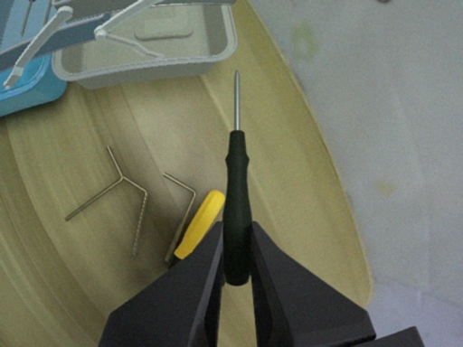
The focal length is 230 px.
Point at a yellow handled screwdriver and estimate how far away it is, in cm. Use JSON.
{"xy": [197, 229], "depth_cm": 21.5}
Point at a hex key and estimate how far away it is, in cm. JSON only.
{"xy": [108, 187], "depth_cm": 20.2}
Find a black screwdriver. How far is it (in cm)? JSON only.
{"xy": [233, 276], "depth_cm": 10.3}
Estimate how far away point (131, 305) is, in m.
0.04
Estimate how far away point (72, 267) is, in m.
0.19
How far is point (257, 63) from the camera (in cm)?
25.2
